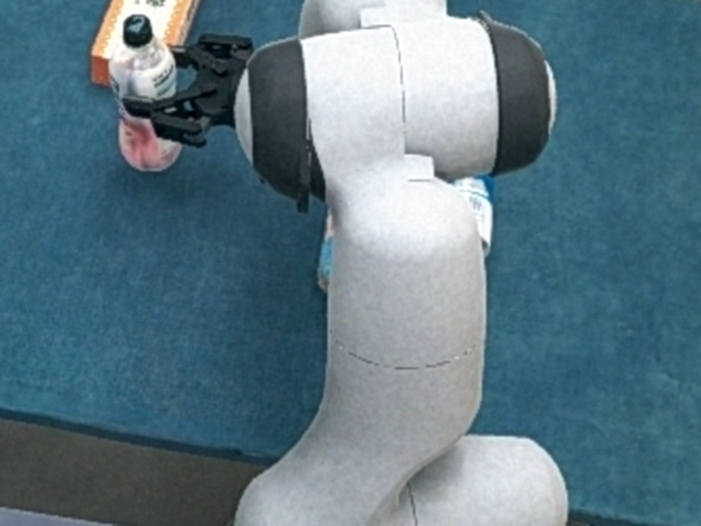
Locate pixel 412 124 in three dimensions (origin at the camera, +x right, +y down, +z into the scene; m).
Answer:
(0.040, -0.092, 1.119)

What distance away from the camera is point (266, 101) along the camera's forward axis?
1118 millimetres

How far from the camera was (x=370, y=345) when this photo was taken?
1.128m

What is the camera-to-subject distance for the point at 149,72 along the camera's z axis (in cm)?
168.9

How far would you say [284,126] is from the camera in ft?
3.660

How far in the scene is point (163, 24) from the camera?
1.917 metres

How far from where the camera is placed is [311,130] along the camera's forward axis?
1116mm

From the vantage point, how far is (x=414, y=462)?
118.1 centimetres

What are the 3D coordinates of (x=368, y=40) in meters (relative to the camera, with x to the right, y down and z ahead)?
(0.012, -0.149, 1.135)

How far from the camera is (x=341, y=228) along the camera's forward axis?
44.18 inches

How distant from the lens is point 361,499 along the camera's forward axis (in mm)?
1199
